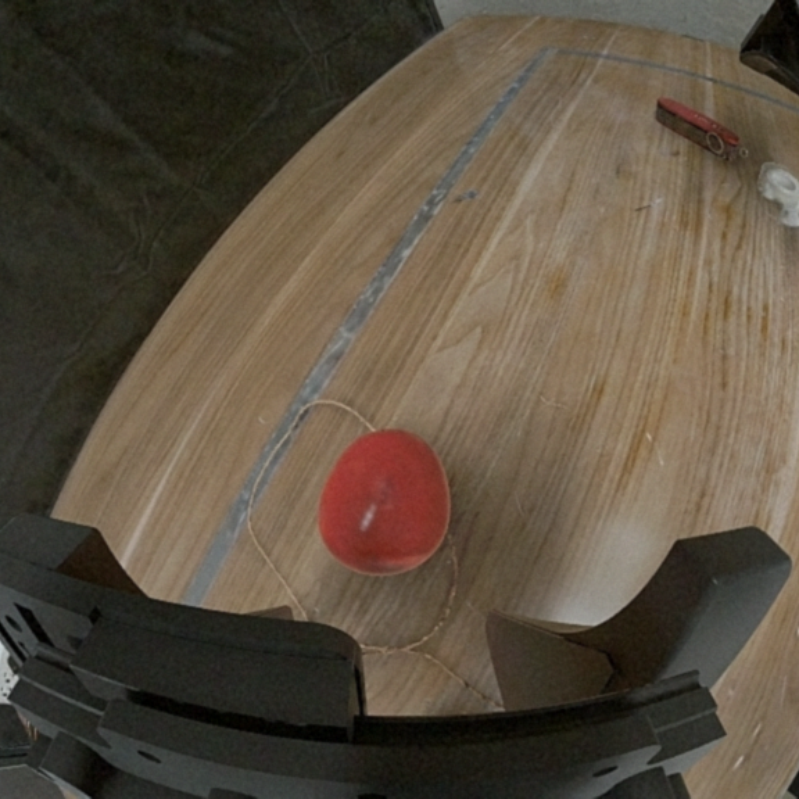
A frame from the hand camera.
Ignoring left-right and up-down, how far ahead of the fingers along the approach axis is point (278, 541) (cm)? 12.7 centimeters
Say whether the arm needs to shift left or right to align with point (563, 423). right
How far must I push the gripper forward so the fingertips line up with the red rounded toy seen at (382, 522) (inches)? 2.5 inches
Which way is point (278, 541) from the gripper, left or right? left
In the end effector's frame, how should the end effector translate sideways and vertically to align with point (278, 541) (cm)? left: 8.5 centimeters, down: 6.8 centimeters
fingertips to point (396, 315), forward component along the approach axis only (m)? 0.234 meters
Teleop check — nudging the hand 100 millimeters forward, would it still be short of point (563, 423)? yep
